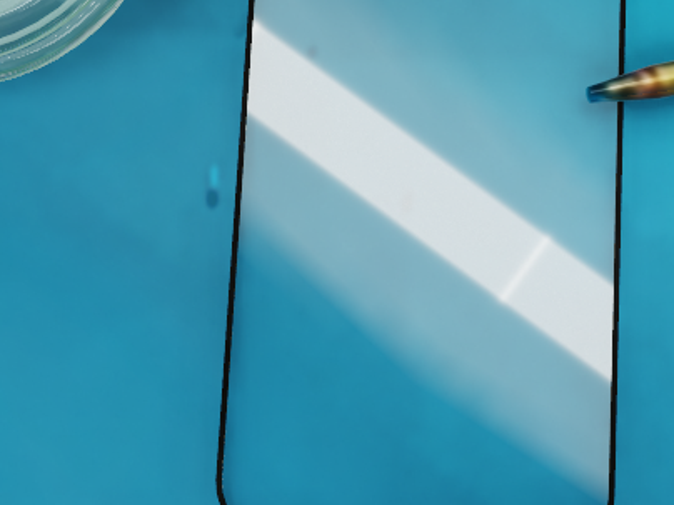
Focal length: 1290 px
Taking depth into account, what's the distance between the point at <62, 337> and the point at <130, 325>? It comes to 1.2 cm.
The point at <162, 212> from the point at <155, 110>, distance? Roughly 1.9 cm.
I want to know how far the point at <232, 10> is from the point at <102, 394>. I'd say 7.6 cm.
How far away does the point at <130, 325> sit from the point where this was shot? Looks like 23.6 cm.
